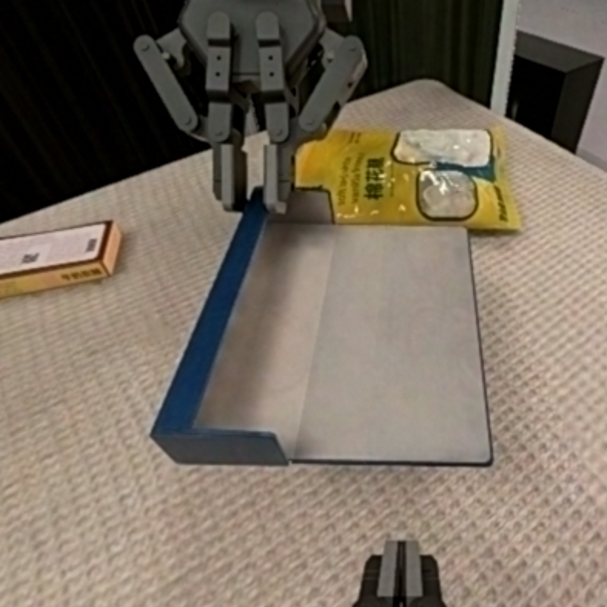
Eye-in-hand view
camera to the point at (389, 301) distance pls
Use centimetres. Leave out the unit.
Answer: 25.5
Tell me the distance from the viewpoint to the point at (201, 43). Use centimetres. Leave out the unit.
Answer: 26.3
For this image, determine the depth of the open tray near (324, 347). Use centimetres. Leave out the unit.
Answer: 24.5
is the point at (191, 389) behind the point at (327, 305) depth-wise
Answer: nope
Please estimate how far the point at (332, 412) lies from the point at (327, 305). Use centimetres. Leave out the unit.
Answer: 6.3
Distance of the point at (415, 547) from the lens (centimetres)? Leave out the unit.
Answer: 18.0
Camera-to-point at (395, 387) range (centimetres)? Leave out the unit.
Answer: 22.2
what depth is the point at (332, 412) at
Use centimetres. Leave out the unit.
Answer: 22.2
